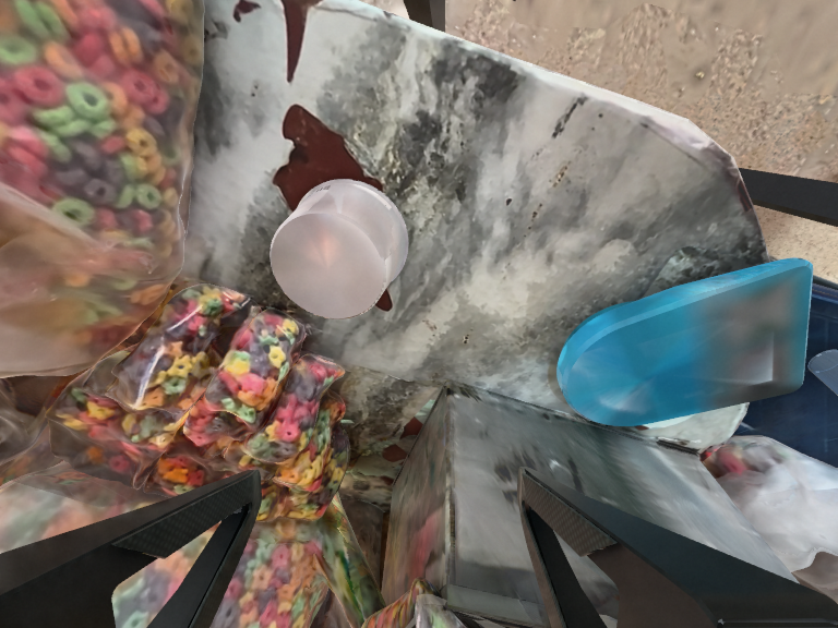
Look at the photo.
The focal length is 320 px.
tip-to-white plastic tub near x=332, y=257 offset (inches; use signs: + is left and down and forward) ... 2, -4, 5
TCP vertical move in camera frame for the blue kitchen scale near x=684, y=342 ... up
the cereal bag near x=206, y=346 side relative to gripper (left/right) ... left
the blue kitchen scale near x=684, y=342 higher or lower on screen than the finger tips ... higher
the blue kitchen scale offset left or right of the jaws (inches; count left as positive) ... -10
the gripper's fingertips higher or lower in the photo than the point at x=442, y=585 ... higher
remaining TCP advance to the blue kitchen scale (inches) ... 7
